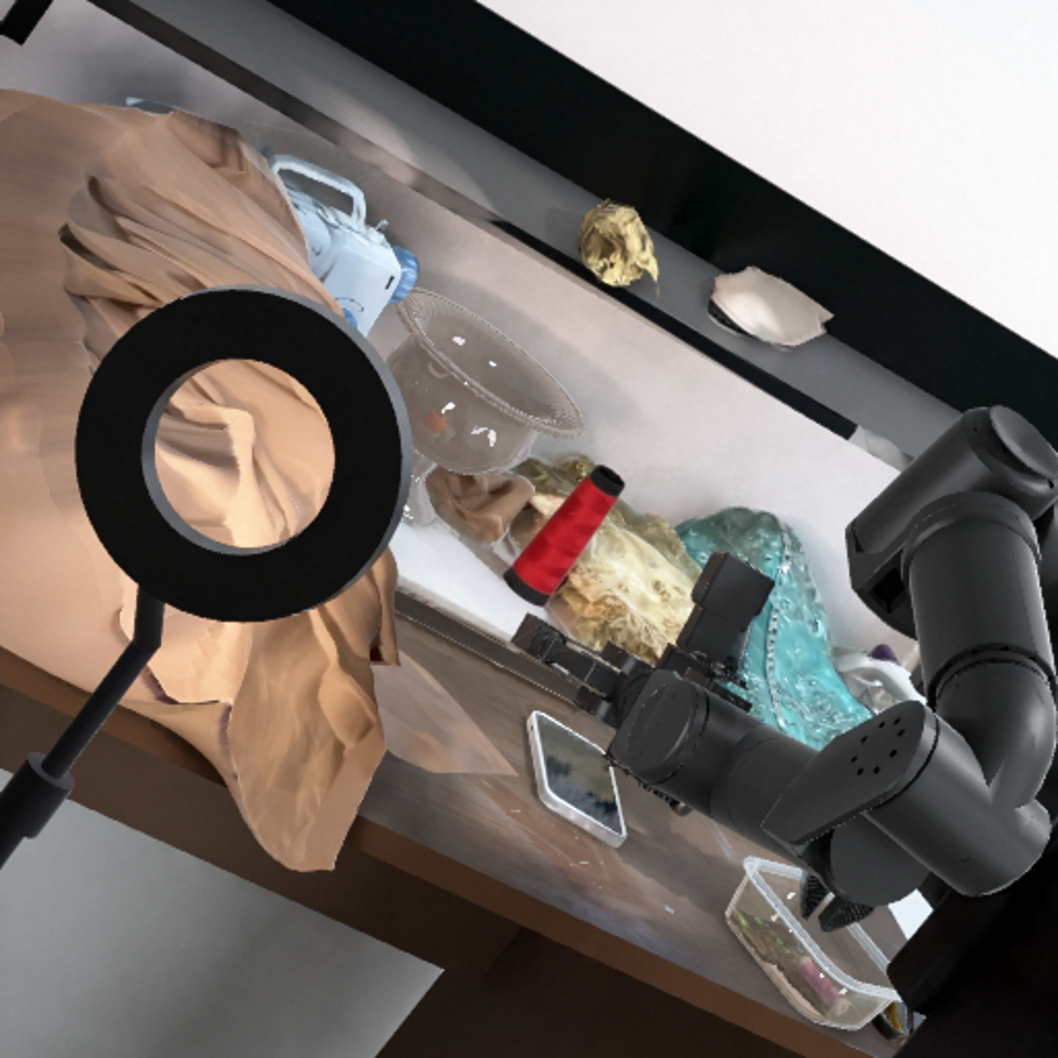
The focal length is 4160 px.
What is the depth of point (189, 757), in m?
2.954
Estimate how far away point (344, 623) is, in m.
3.038
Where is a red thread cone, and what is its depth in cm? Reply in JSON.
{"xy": [552, 550], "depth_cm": 349.6}
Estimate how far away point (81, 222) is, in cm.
298.1
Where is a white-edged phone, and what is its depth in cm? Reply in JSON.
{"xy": [571, 792], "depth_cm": 331.1}
